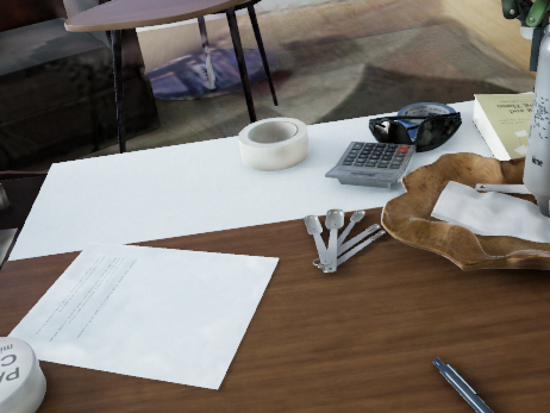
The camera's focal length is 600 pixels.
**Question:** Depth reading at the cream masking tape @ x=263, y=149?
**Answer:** 92.6 centimeters

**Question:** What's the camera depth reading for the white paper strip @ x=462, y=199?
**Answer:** 75.5 centimeters

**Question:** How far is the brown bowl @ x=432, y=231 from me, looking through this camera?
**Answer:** 67.0 centimeters

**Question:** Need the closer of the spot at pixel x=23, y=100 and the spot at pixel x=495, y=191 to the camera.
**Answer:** The spot at pixel x=495, y=191

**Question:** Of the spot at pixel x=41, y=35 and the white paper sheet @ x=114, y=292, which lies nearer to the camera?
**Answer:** The white paper sheet @ x=114, y=292

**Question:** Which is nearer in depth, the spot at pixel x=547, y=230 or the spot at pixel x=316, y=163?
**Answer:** The spot at pixel x=547, y=230

